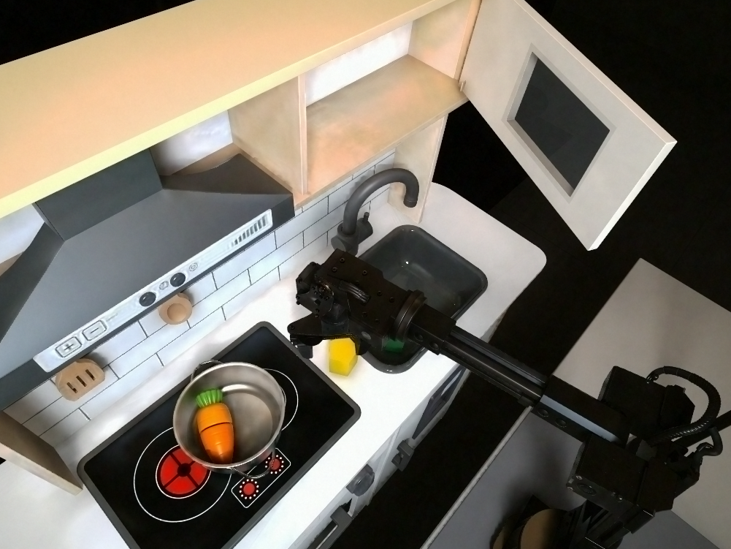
> Please report the distance between the lens and the carrot @ (212,441).
53.6 cm.
> Is the microwave door @ (564,119) more remote from the camera than the tap spout @ (353,209)? Answer yes or no.
No.
> Which of these is closer to the viewer: pixel (700,191) or pixel (487,220)?
Pixel (487,220).
> Judging by depth only, is pixel (201,167) nearer to the viewer than pixel (242,447)? Answer yes or no.
Yes.
